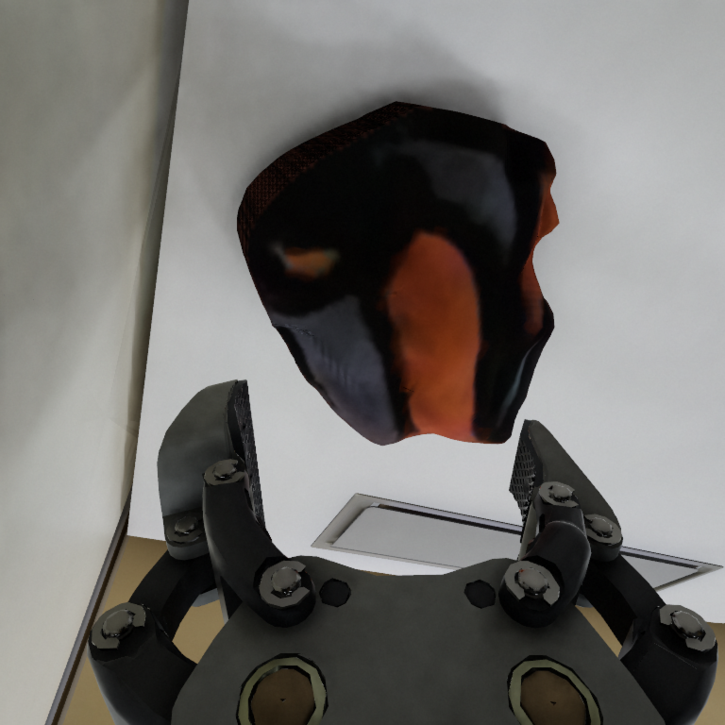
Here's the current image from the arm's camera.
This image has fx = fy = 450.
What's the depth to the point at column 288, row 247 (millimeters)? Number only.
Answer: 167
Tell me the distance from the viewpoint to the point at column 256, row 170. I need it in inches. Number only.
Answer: 8.2
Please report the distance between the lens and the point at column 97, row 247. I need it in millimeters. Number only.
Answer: 180
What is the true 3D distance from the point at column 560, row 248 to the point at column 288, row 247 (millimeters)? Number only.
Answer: 149
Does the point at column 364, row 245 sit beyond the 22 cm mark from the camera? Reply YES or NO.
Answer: NO
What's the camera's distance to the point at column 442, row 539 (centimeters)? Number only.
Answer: 50.3
